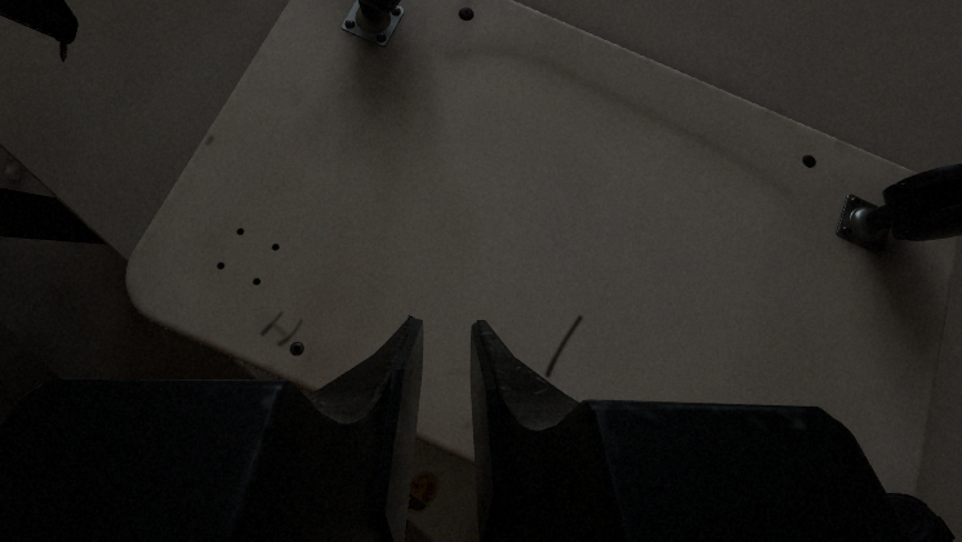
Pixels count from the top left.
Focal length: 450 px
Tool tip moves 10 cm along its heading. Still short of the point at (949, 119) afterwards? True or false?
True.

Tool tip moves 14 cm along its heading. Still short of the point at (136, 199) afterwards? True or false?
True.

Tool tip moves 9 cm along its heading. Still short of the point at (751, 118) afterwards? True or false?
True.

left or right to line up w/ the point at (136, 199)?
Left, as far as I can tell.

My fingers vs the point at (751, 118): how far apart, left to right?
Close to 8.2 in right.

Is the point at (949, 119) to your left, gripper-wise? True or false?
False.

